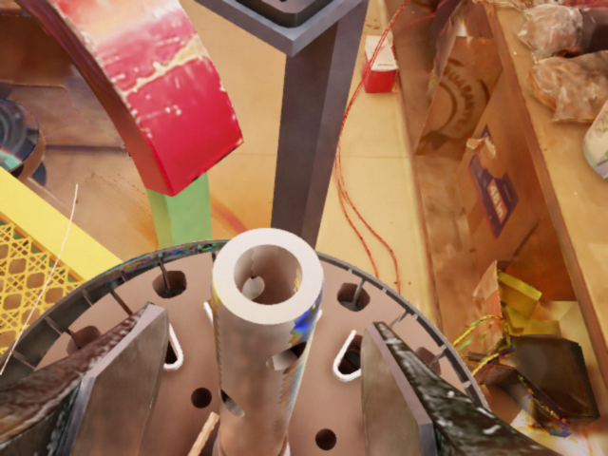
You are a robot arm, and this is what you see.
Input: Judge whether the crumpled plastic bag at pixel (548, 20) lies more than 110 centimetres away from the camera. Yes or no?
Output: No
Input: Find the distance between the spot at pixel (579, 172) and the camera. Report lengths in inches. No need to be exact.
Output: Depth: 22 inches.
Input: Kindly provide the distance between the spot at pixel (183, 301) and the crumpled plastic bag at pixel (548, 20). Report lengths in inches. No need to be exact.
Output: That's roughly 23 inches.
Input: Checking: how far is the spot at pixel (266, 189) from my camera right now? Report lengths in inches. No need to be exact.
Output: That's 41 inches.
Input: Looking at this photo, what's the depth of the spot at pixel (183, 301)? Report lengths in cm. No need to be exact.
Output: About 18 centimetres from the camera.
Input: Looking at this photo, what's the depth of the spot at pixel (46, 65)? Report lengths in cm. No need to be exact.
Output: The camera is 116 centimetres from the spot at pixel (46, 65).
